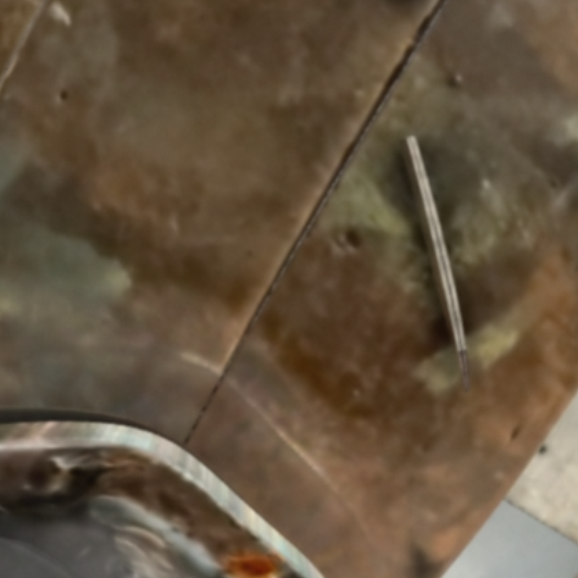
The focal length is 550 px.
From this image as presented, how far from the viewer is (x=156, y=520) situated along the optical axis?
0.16 metres

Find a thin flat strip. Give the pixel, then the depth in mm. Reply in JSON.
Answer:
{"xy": [442, 262], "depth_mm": 223}

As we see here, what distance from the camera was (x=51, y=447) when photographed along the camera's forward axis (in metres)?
0.14

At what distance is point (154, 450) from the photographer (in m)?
0.15

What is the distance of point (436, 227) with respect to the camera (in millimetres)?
220

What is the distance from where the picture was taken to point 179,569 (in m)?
0.16

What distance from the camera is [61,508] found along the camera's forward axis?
14.6cm
